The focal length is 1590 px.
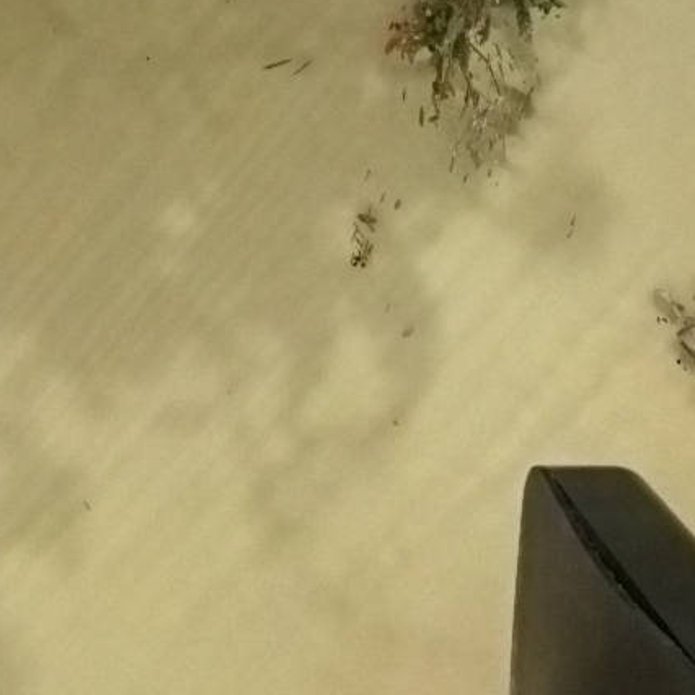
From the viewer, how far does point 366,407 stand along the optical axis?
1.346 ft

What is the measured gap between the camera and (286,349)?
0.407 metres

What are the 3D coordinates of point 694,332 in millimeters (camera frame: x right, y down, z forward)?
(88, -4, 418)

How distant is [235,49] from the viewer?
40.3 cm

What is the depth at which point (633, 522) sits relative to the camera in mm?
94

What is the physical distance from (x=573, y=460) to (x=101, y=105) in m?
0.151

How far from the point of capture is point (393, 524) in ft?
1.353

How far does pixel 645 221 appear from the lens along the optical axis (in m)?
0.416

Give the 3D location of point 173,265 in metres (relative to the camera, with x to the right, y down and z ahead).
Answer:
(-0.044, -0.021, 0.403)

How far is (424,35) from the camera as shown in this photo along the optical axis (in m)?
0.375

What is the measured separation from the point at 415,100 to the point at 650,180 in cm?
6.3

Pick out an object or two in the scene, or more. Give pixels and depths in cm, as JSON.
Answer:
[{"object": "plant", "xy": [464, 4], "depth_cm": 33.1}]

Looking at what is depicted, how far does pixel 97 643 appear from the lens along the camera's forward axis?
0.406m
